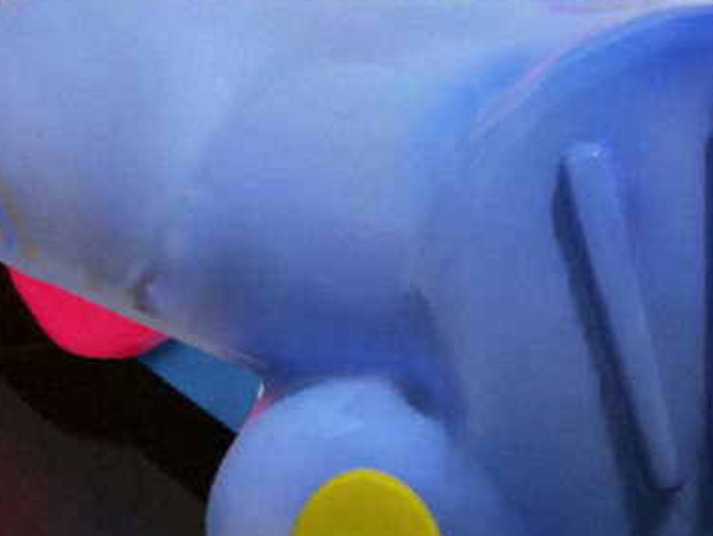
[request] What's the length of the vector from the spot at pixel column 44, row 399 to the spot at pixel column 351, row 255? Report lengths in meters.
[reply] about 0.258 meters
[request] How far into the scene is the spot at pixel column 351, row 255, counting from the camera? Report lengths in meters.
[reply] about 0.091 meters
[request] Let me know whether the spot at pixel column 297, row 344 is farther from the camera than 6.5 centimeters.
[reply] yes
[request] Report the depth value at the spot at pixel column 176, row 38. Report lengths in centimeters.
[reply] about 9.6 centimeters
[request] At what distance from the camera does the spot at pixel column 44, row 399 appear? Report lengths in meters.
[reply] about 0.332 meters
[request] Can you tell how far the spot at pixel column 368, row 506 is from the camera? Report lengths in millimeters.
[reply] about 91 millimeters
